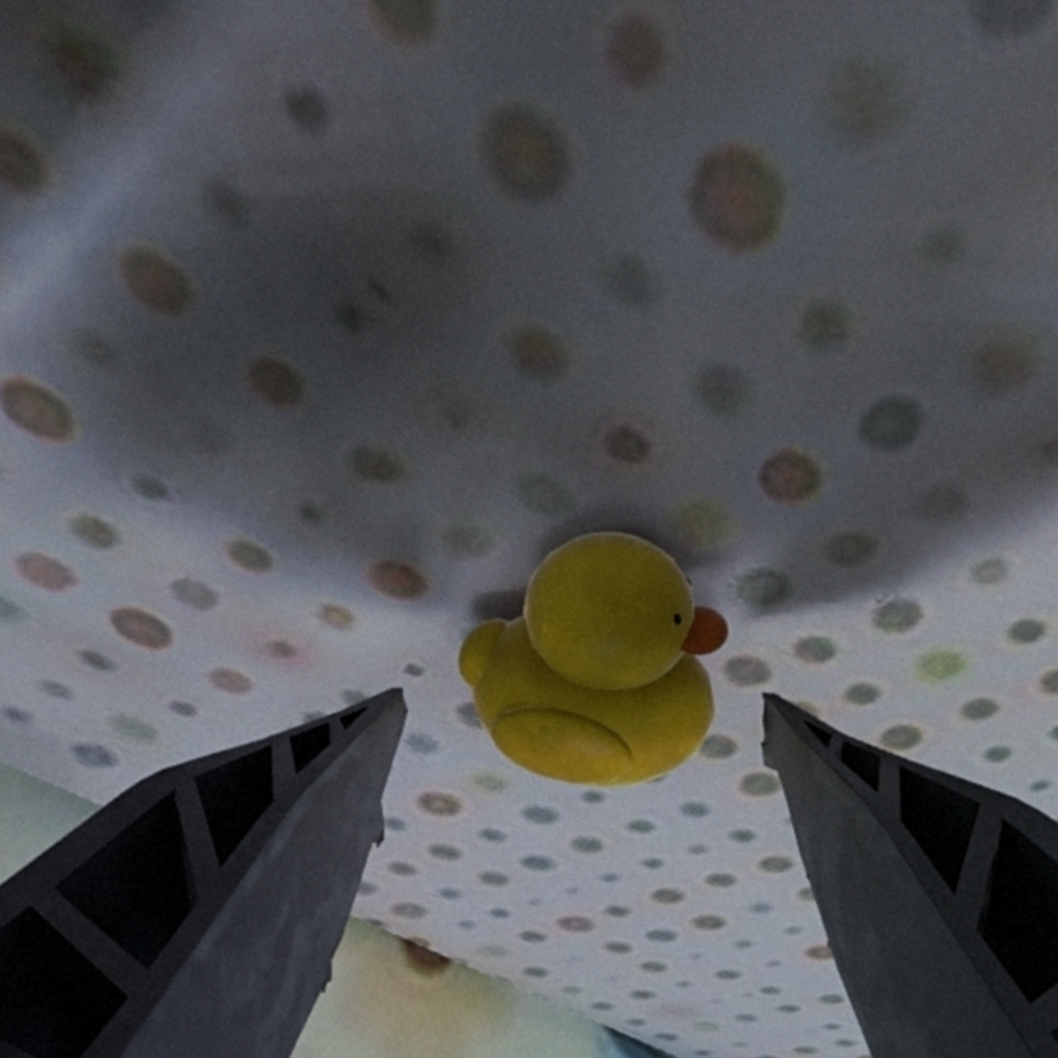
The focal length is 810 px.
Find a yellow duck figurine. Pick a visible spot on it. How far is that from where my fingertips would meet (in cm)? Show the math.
Where the fingertips would meet: pixel (583, 744), depth ≈ 12.0 cm
Yellow duck figurine: pixel (600, 622), depth ≈ 10.5 cm
Ahead = object depth - fingertip depth = 10.5 - 12.0 = -1.5 cm
Right of the fingertips ≈ 0.2 cm
Down from the fingertips ≈ -2.0 cm
Straight-line distance = √(ahead² + right² + down²) = √((-1.5)² + 0.2² + (-2.0)²) = 2.5 cm
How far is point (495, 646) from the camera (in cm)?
12.2
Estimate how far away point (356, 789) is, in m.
0.094
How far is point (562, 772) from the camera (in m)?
0.112
